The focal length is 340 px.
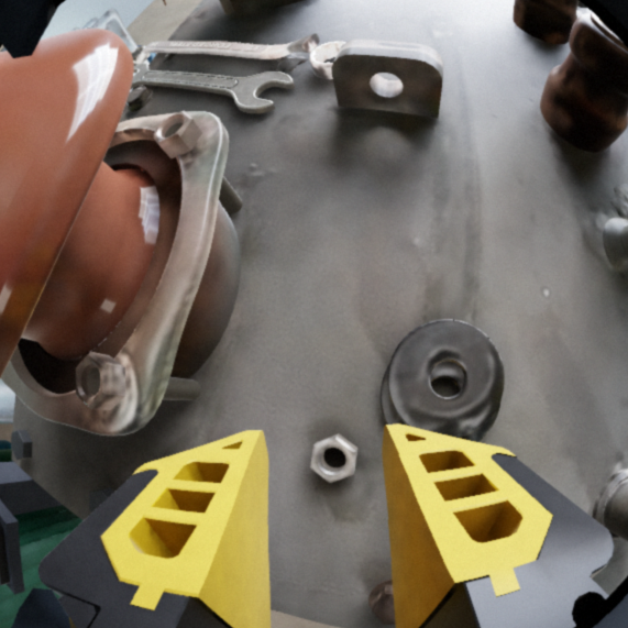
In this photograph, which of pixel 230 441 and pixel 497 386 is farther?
pixel 497 386

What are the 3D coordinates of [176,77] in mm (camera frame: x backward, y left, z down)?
(-187, 101, -169)

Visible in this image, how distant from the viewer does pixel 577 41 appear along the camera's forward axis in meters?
0.079

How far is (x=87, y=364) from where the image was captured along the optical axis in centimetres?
8.1

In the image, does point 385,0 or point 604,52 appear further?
point 385,0

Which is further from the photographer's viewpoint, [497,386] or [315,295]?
[315,295]

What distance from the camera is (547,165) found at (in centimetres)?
12.4

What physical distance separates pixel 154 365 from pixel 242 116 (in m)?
0.150

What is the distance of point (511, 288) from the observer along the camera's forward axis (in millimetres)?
117

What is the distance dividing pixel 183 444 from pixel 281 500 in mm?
48

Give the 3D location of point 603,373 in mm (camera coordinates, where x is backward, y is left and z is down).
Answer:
(-100, -118, 25)

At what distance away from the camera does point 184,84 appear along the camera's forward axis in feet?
0.594

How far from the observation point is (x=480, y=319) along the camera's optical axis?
117 mm

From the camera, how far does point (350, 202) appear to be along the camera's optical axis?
5.47 inches

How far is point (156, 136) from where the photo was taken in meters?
0.097

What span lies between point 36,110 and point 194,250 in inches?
2.28

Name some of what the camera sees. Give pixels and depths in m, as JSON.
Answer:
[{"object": "dark washer", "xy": [429, 415], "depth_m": 0.109}, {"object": "silver ring spanner", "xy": [254, 48], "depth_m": 0.175}, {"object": "grey metal lug", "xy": [422, 59], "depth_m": 0.110}, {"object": "steel nut", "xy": [351, 452], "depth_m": 0.108}]

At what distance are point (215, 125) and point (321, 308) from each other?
0.262ft
